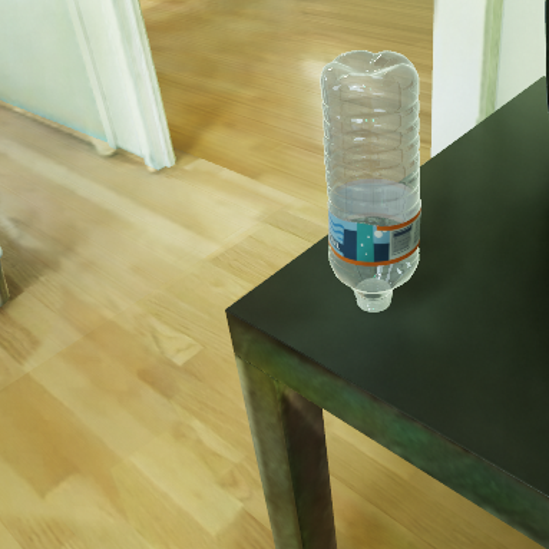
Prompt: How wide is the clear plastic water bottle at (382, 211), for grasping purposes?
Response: 6.1 cm.

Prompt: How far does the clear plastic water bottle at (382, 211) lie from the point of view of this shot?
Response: 43.4 cm.

